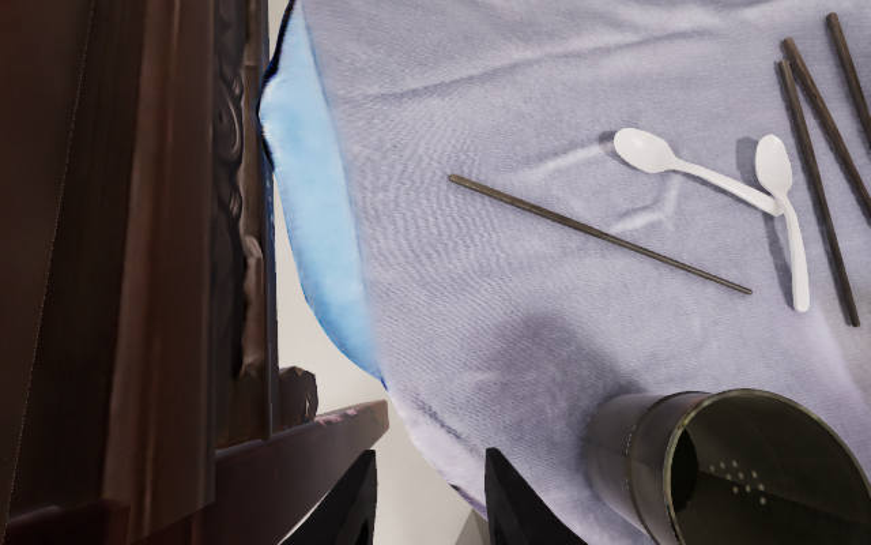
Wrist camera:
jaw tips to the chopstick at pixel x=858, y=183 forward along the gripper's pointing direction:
23.0 centimetres
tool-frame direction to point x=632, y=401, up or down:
Down
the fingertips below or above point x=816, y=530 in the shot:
Above
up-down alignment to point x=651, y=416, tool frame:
4.8 centimetres down
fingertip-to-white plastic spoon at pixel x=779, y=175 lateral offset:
29.5 centimetres right
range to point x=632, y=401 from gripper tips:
18.1 centimetres
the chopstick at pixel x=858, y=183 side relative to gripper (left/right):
Right
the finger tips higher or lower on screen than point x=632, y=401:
Lower
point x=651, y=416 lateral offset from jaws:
11.4 centimetres right
